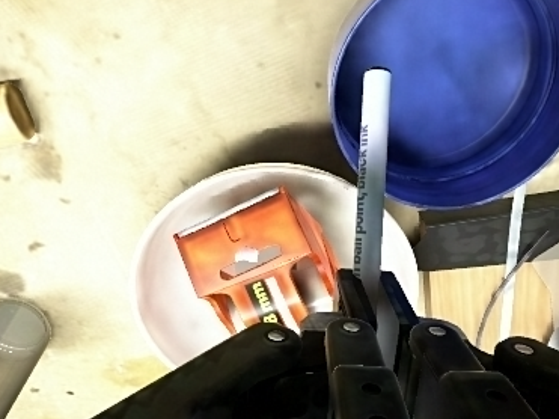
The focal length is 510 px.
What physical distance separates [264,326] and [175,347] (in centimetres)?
17.7

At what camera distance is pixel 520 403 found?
9.1 centimetres

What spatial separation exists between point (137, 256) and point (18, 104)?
0.096 meters

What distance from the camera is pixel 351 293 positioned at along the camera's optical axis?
144 mm

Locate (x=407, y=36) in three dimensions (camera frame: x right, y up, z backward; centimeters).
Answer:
(6.2, 8.3, -24.5)

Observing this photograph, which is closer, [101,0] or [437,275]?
[101,0]

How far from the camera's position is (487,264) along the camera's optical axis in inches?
11.20

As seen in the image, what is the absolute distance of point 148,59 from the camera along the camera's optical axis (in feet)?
0.828

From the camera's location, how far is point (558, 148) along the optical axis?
0.728 feet

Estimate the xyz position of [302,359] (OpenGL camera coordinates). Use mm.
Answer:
(5, -34, -117)

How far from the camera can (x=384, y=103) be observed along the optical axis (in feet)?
0.518

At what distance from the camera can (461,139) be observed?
268mm

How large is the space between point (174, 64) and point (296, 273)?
0.120 m

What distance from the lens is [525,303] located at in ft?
0.975

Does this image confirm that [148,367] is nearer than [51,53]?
No

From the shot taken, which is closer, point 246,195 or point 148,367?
point 246,195

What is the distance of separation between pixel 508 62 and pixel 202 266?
0.178m

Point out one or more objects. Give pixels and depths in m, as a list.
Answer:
- blue pot [499, 30]: 0.244 m
- white zip tie [511, 241]: 0.276 m
- white ball pen [374, 112]: 0.157 m
